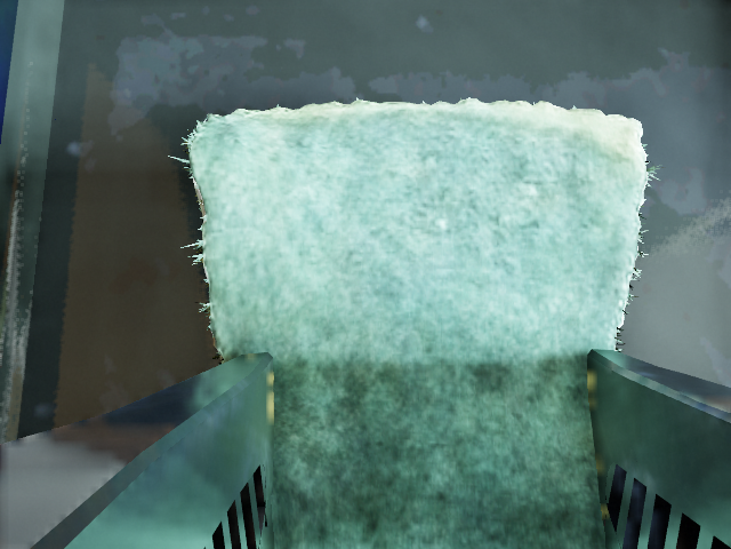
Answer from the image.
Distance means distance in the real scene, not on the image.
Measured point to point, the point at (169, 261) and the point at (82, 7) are 2.2 inches apart.
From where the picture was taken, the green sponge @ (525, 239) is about 3.2 inches away.
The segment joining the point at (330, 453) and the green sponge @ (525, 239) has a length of 1.3 inches.
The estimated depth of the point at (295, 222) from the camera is 3.1 inches.
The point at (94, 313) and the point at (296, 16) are 2.7 inches apart.
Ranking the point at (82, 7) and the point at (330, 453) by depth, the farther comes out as the point at (82, 7).
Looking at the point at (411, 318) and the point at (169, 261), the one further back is the point at (169, 261).
